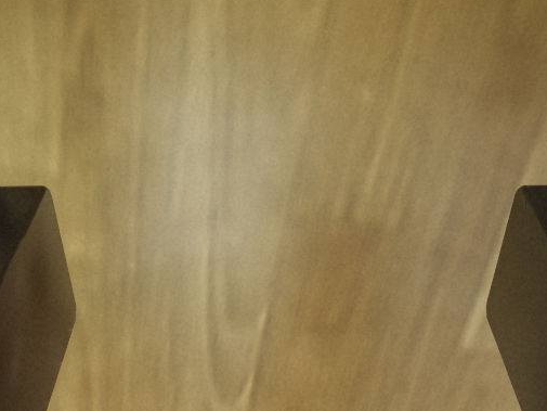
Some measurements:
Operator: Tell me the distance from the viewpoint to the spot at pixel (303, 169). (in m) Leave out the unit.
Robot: 0.159
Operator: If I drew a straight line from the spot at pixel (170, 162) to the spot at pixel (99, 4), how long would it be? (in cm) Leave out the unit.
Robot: 3.8
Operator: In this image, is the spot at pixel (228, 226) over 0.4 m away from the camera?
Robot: no
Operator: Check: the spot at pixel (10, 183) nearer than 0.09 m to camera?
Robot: no
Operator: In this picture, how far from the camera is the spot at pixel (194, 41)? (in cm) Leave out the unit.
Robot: 14.4
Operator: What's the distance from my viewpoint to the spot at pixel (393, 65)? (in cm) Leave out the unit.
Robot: 14.7
